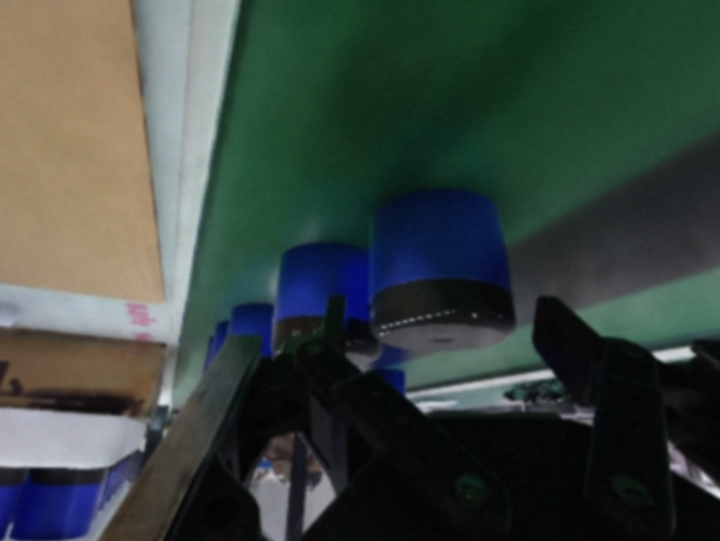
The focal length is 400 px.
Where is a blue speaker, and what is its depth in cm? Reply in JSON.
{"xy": [421, 296], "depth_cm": 14.4}
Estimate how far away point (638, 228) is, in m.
0.189
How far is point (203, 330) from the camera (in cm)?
39.9
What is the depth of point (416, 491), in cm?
6.8
